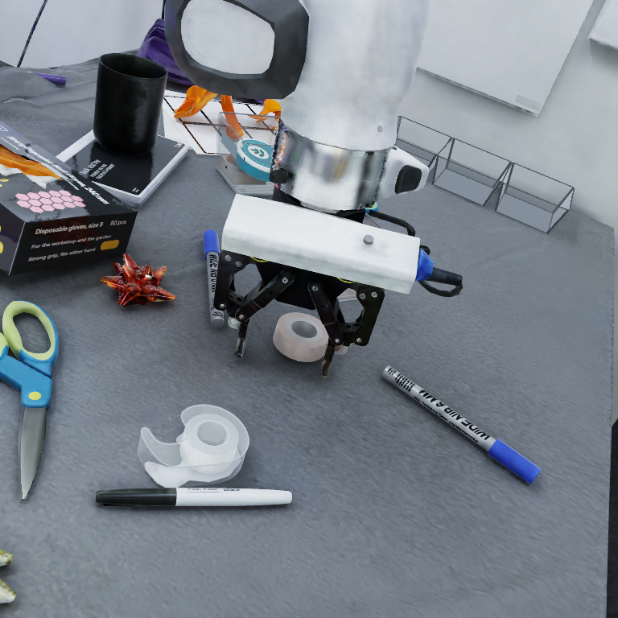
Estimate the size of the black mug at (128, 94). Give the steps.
Physical size ~ 12.9 cm
Edge pixels: (118, 153), (135, 55)
Size in pixels = sqrt((135 - 118)**2 + (153 - 55)**2) = 99 px
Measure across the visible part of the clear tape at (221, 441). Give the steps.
Physical size ~ 8.0 cm
Edge pixels: (145, 471), (245, 427)
Size in pixels = sqrt((245 - 145)**2 + (471 - 427)**2) = 109 px
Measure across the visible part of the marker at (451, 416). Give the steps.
Physical size ~ 12.1 cm
Edge pixels: (384, 369), (492, 445)
Size in pixels = sqrt((492 - 384)**2 + (445 - 369)**2) = 132 px
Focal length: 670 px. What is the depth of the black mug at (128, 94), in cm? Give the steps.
Depth = focal length * physical size / size in pixels = 670 * 12.9 / 99 = 87.3 cm
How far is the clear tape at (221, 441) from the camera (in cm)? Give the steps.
Depth = focal length * physical size / size in pixels = 670 * 8.0 / 109 = 49.2 cm
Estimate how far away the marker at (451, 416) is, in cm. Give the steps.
Depth = focal length * physical size / size in pixels = 670 * 12.1 / 132 = 61.4 cm
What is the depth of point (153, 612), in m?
0.407
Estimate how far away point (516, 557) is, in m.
0.520
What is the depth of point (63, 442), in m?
0.491
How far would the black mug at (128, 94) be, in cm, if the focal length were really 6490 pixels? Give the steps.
Depth = focal length * physical size / size in pixels = 6490 * 12.9 / 99 = 845.7 cm
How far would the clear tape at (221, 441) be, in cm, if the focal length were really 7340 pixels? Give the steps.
Depth = focal length * physical size / size in pixels = 7340 * 8.0 / 109 = 538.7 cm
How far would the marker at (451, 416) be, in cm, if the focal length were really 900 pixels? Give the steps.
Depth = focal length * physical size / size in pixels = 900 * 12.1 / 132 = 82.5 cm
